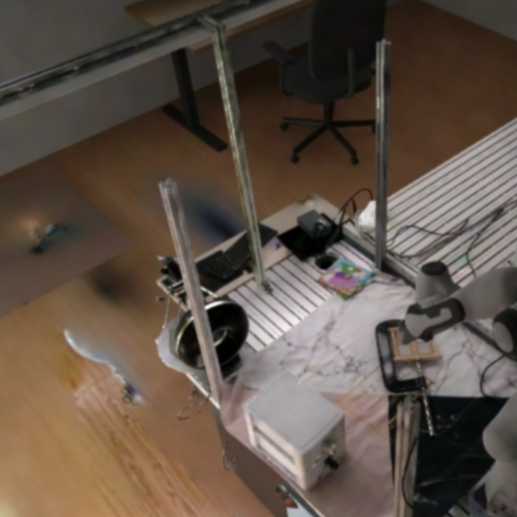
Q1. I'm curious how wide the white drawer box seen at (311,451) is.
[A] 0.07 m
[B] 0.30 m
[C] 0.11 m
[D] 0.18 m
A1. B

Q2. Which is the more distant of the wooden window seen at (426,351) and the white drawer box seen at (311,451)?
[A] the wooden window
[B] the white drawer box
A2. A

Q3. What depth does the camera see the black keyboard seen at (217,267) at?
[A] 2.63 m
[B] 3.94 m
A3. A

